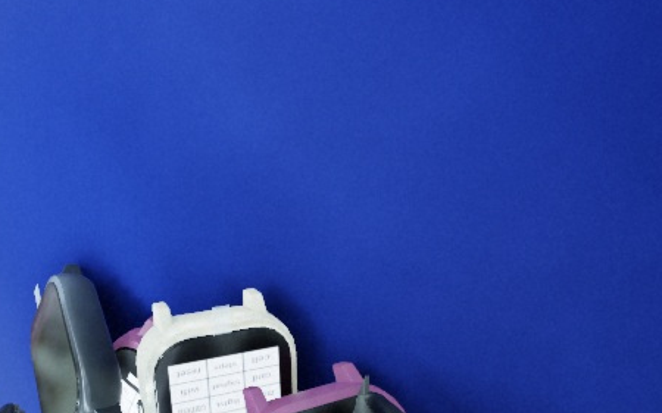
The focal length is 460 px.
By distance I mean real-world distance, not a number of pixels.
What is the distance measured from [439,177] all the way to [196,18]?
71mm

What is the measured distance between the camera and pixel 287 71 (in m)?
0.115

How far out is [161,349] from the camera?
0.097 m

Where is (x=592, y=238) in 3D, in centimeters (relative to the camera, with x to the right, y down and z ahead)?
(4.4, 0.7, 10.9)

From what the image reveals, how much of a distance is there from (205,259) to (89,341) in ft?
0.136

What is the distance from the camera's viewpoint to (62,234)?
0.140 meters

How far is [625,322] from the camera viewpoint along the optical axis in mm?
111

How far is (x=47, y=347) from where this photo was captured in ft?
0.401

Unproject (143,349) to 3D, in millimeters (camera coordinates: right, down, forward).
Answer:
(-45, 34, 99)

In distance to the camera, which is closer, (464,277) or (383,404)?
(383,404)

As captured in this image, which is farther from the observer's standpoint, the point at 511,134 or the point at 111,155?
the point at 111,155

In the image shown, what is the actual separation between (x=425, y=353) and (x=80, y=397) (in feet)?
0.289

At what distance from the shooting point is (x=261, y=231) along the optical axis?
4.87 inches

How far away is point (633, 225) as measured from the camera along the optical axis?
108 millimetres

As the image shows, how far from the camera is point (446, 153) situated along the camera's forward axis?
11.2 centimetres

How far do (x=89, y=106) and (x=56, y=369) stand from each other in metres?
0.083
